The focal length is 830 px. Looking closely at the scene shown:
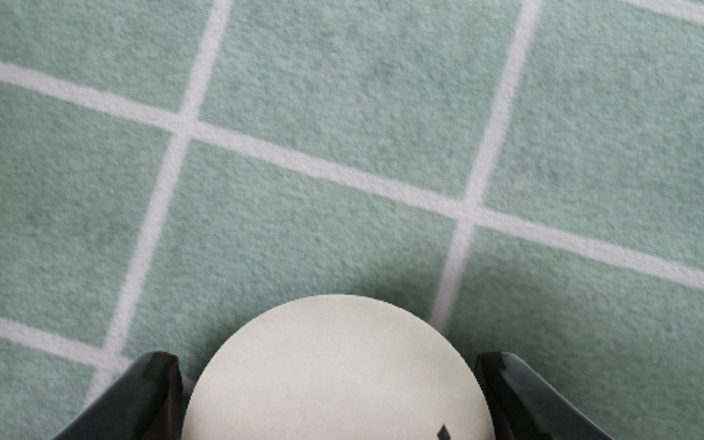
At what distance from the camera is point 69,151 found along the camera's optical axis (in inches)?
5.23

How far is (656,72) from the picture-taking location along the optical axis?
5.30 inches

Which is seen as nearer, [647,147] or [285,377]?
[285,377]

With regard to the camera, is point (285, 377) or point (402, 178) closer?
point (285, 377)

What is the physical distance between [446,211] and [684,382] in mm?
45

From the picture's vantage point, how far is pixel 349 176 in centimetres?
13.3

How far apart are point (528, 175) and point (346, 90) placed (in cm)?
3.2

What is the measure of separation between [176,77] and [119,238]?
28mm

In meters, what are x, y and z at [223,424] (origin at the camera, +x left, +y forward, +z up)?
(0.015, 0.093, -0.023)

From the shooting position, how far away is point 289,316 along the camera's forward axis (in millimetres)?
100

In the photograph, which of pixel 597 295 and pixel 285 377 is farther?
pixel 597 295

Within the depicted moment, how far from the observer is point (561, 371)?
0.131 metres

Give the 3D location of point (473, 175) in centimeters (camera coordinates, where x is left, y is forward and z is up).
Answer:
(-1.9, 13.4, 0.7)

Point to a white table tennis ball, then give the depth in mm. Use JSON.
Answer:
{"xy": [389, 405], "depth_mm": 90}

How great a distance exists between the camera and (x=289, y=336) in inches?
3.80

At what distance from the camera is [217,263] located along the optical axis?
130 millimetres

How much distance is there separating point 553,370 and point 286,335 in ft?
0.175

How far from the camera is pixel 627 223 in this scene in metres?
0.134
